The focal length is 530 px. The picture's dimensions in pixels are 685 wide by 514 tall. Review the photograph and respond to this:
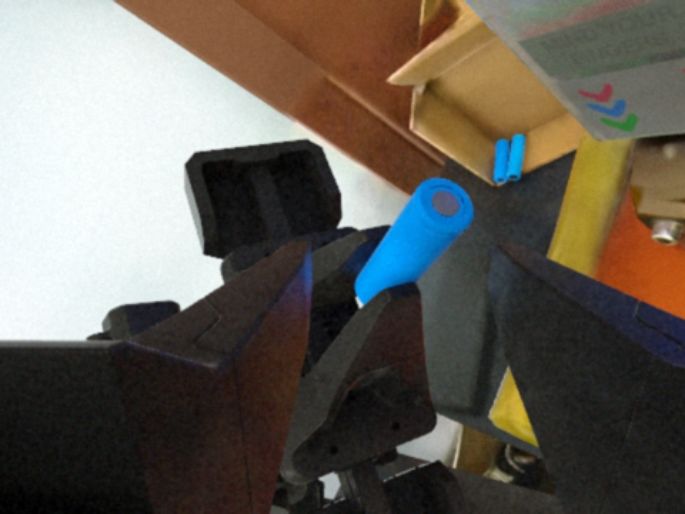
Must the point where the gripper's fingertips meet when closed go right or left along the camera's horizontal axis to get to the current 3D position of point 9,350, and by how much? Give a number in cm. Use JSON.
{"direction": "left", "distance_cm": 3.4}

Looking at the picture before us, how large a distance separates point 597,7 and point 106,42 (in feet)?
2.115

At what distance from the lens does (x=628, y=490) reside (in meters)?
0.064

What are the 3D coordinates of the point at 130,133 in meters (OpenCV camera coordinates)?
(-0.266, -0.155, 0.672)

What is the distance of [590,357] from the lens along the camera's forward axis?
0.231 feet

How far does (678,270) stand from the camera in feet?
0.929

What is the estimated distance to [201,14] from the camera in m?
0.689

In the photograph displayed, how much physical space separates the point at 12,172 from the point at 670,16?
2.166 ft

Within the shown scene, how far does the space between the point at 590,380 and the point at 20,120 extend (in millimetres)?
691

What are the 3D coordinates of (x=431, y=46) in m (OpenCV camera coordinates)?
(0.077, -0.181, 0.450)

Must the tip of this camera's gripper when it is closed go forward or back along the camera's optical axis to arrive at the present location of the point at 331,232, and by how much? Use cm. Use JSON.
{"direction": "forward", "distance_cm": 10.2}

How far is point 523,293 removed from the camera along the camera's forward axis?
90 mm

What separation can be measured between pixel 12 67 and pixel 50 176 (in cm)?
12.3

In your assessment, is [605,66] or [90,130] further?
[90,130]

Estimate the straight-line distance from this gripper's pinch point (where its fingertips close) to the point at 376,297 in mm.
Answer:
26

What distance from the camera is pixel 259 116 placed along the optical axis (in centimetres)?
76.0

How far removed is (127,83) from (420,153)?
1.543ft

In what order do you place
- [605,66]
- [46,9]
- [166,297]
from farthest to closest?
[166,297]
[46,9]
[605,66]

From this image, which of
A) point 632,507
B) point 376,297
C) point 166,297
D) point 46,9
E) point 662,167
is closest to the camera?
point 632,507

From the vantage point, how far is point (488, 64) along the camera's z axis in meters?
0.486

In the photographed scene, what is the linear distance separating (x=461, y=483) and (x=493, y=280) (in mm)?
584

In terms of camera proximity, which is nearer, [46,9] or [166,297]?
[46,9]

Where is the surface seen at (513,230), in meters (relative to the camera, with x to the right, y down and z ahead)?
(0.174, -0.027, 0.532)

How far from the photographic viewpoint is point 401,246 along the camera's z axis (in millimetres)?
124

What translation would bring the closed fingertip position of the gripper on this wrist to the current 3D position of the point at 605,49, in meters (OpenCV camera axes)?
(0.069, -0.066, 0.049)

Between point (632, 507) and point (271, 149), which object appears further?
point (271, 149)

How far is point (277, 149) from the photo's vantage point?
0.772 ft
